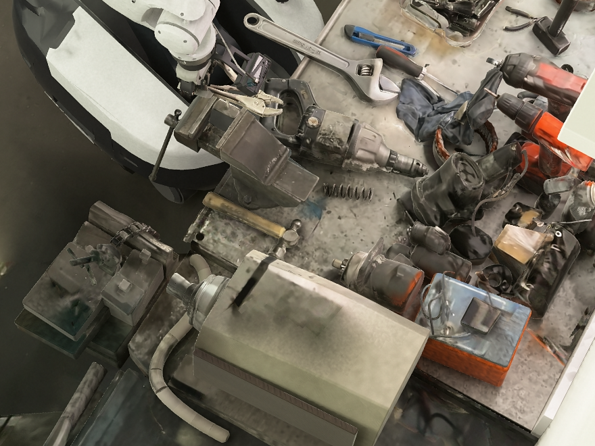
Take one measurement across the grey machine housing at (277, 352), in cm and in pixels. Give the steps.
True size ≈ 24.2 cm
Edge pixels: (251, 404), (316, 275)
Size in the image = √((316 − 251)² + (404 − 275)²) = 144 px
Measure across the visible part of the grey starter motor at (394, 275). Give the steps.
True size ≈ 13.6 cm
Edge pixels: (352, 254), (419, 288)
Size in the image = √((419 − 352)² + (288 − 254)²) = 75 px
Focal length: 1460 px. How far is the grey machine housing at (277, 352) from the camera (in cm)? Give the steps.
Distance = focal length × true size ÷ size in the image = 1460 × 24.2 ÷ 144 = 245.4 cm
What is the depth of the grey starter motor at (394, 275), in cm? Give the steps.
Distance = focal length × true size ÷ size in the image = 1460 × 13.6 ÷ 75 = 264.7 cm
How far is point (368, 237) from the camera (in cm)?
274.6
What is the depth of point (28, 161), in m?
3.667
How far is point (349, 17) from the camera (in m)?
2.943
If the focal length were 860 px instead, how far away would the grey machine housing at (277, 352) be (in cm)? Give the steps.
Distance = focal length × true size ÷ size in the image = 860 × 24.2 ÷ 144 = 144.5 cm
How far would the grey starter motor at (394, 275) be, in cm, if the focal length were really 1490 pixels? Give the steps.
Distance = focal length × true size ÷ size in the image = 1490 × 13.6 ÷ 75 = 270.2 cm
